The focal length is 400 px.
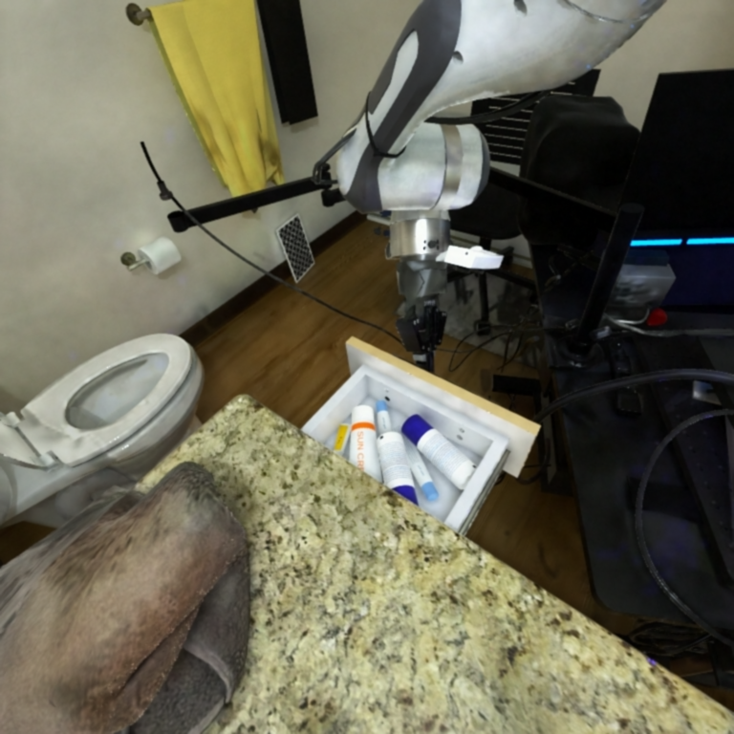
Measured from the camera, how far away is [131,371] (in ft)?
4.178

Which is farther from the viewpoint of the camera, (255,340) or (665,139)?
(255,340)

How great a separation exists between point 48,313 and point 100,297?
0.535 feet

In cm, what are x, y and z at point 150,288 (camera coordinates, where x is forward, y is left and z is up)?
(154.5, 82.7, 30.1)

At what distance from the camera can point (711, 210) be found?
625mm

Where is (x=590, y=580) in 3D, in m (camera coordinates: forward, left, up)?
(0.464, -0.256, -0.245)

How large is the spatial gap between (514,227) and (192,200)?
121.4cm

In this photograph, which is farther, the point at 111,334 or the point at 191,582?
the point at 111,334

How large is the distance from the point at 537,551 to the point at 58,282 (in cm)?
167.3

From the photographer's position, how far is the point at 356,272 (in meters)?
2.110

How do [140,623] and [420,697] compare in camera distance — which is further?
[420,697]

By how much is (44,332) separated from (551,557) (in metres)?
1.704

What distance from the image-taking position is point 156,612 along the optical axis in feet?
0.857

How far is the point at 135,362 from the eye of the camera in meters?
1.269

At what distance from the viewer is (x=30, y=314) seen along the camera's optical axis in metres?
1.264

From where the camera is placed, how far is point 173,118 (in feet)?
4.489

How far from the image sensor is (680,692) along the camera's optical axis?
29.9 cm
